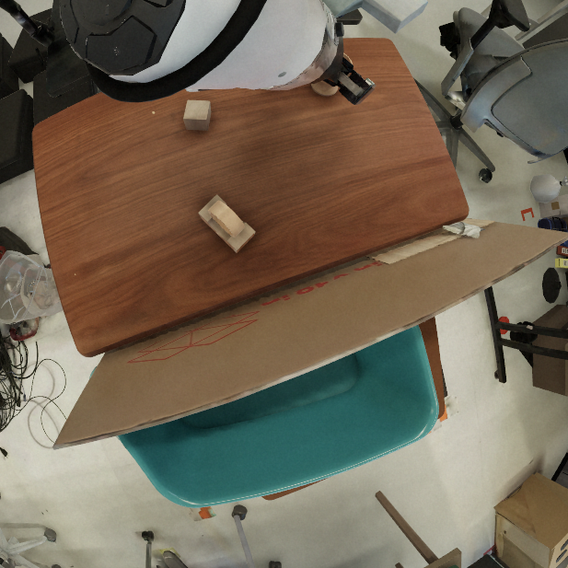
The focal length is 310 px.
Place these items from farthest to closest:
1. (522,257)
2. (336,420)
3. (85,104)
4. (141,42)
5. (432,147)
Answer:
(336,420), (432,147), (85,104), (522,257), (141,42)

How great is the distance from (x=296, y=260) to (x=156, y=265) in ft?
0.55

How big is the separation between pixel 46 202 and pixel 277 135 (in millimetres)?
320

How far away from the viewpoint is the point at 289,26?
0.346 feet

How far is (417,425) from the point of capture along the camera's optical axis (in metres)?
0.38

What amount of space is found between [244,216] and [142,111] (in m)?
0.20

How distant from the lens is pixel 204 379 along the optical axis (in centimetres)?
23.7

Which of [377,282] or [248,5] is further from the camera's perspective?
[377,282]

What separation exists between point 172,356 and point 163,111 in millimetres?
304

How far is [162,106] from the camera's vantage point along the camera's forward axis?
344 mm

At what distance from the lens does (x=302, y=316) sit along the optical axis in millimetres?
302

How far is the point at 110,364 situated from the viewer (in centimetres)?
31.7

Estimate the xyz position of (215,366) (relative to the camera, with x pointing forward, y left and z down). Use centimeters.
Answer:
(25.3, 5.8, 7.0)

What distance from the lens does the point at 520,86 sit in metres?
0.53

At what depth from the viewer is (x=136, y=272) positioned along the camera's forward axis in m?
0.34

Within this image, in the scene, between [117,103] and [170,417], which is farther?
[117,103]

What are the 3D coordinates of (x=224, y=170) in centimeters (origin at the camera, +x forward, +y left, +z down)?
(35.8, 7.4, -13.8)
